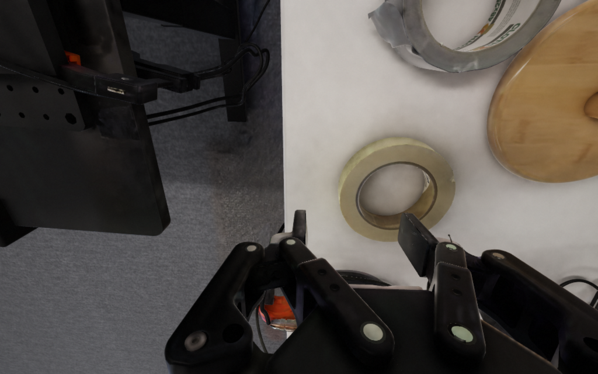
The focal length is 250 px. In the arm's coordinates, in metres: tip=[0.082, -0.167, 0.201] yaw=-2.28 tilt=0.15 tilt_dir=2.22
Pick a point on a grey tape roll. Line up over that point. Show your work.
Grey tape roll: pixel (488, 47)
Where the gripper would land: (337, 159)
Offset right in the picture ~ 0.093 m
Offset up in the picture ~ 0.106 m
Picture right, in the arm's axes = (cos(yaw), sin(yaw)) = (cos(-2.28), sin(-2.28)) = (-0.651, -0.759)
Picture up, in the arm's axes = (-sin(yaw), cos(yaw)) = (0.759, -0.651)
Move = offset right * picture right + offset up * picture up = 0.093 * (-0.651, -0.759) + 0.106 * (0.759, -0.651) = (0.020, -0.140) m
Target = tip + move = (0.082, -0.167) + (0.020, -0.140) = (0.102, -0.307) m
Distance to move = sqrt(0.020**2 + (-0.140)**2) = 0.141 m
Lined up before moving (within 0.02 m)? 0.141 >= 0.02, so no
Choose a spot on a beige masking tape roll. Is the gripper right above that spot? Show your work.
Beige masking tape roll: pixel (376, 229)
Where the gripper would land: (337, 159)
Offset right in the picture ~ 0.049 m
Offset up in the picture ~ -0.073 m
Picture right, in the arm's axes = (cos(yaw), sin(yaw)) = (cos(-2.28), sin(-2.28)) = (-0.651, -0.759)
Picture up, in the arm's axes = (-sin(yaw), cos(yaw)) = (0.759, -0.651)
Move = offset right * picture right + offset up * picture up = 0.049 * (-0.651, -0.759) + (-0.073) * (0.759, -0.651) = (-0.087, 0.010) m
Target = tip + move = (0.082, -0.167) + (-0.087, 0.010) = (-0.005, -0.157) m
Distance to move = sqrt((-0.087)**2 + 0.010**2) = 0.088 m
Lined up (within 0.02 m)? 0.088 >= 0.02, so no
